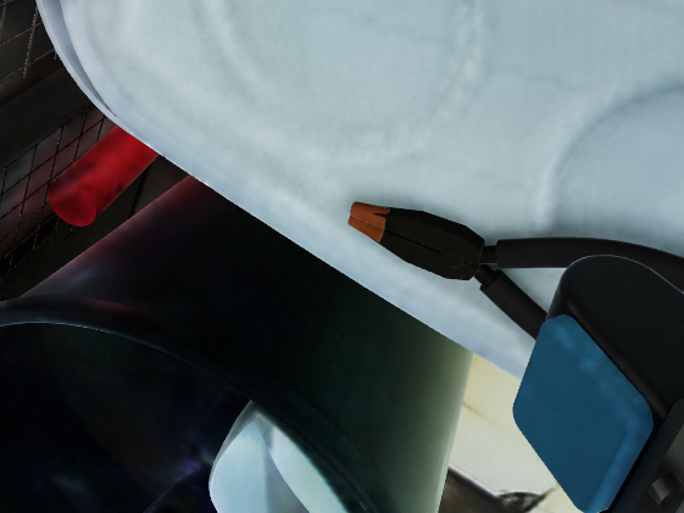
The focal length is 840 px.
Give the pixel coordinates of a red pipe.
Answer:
[88,200]

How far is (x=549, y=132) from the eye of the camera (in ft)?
0.66

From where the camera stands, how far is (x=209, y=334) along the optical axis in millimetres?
830

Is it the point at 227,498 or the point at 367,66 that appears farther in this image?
the point at 227,498

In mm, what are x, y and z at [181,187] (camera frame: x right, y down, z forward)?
(-224, -97, 1151)

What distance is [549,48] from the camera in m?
0.19

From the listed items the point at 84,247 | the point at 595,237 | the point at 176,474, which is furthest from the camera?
the point at 84,247

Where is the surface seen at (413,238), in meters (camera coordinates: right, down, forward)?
(0.019, -0.005, 0.227)

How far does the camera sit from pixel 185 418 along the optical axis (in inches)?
40.52

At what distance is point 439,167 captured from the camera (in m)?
0.22

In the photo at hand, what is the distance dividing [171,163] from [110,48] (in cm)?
140.1

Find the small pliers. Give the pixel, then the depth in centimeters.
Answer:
[401, 238], 22.9 centimeters

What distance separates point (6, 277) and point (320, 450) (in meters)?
0.73

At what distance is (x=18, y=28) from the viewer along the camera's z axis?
1.55 m

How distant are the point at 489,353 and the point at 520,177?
0.201 feet

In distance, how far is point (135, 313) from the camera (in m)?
0.81

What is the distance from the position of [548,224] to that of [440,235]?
2.8 cm

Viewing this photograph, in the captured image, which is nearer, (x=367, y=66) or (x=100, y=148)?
(x=367, y=66)

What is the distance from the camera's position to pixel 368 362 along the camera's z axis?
0.93 meters
